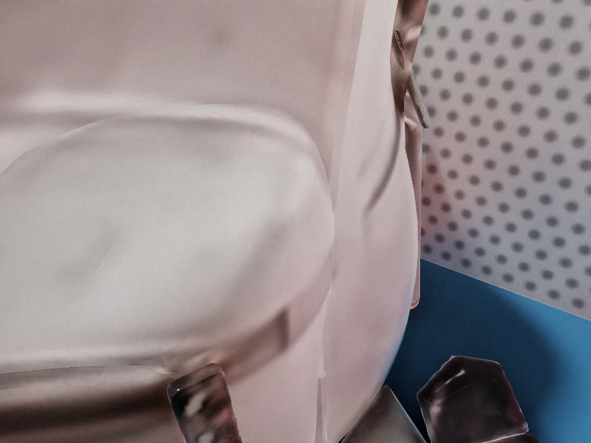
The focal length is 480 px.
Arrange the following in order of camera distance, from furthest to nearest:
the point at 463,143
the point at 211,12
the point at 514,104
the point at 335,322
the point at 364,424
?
the point at 463,143, the point at 514,104, the point at 364,424, the point at 335,322, the point at 211,12

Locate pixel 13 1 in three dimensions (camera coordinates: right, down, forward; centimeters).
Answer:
(-3.9, -3.0, 6.7)

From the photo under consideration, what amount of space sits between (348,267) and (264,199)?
0.049 metres

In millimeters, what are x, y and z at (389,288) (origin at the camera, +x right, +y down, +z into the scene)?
(29, 21, 146)

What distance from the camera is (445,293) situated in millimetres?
243

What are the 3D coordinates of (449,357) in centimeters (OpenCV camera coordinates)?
(6.8, 6.0, 20.8)

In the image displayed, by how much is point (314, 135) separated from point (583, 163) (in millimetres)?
158

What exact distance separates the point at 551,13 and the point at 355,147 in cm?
13.3

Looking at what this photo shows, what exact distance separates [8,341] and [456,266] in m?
0.221

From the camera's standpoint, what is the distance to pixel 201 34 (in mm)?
77

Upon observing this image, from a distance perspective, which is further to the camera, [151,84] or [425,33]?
[425,33]

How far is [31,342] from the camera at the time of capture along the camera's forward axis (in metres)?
0.082

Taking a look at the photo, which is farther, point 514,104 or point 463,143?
point 463,143

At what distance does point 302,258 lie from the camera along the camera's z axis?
0.290ft

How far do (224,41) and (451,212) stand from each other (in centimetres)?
19.2

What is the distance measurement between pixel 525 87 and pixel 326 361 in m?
0.149

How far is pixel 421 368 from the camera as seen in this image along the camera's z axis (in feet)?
0.670

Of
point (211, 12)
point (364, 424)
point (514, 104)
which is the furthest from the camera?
point (514, 104)

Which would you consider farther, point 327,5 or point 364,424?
point 364,424

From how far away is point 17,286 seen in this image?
8.1 cm

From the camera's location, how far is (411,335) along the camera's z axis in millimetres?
220

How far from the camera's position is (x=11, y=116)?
7.6cm

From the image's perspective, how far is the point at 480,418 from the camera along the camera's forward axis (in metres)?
0.158
